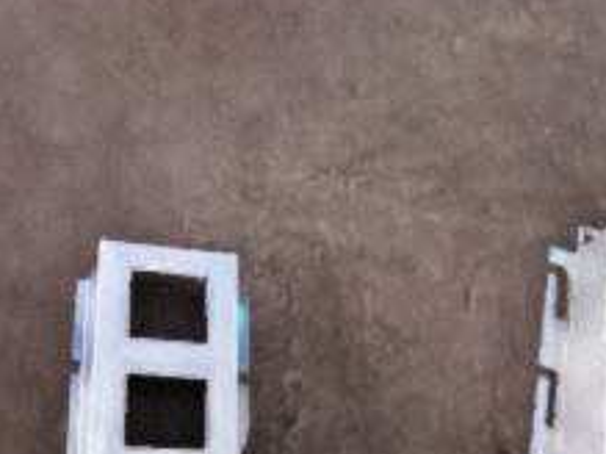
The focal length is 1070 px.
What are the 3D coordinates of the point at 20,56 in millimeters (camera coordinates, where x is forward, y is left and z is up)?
(238, 61, 37)

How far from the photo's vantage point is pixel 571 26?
291 mm

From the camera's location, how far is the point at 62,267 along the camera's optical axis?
22.0 centimetres

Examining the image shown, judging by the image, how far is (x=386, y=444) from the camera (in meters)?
0.223

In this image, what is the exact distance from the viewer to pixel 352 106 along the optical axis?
258mm

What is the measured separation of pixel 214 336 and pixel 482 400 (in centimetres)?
6.8

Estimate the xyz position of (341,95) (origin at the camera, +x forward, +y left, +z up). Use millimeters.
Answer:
(259, -9, 31)

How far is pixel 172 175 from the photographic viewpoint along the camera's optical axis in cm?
23.6

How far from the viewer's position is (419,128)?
261 millimetres

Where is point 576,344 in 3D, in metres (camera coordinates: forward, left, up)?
(0.241, -0.063, -0.027)

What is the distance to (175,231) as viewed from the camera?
231 millimetres

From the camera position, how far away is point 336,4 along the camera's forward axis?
10.64 inches

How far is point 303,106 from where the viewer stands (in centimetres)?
25.4
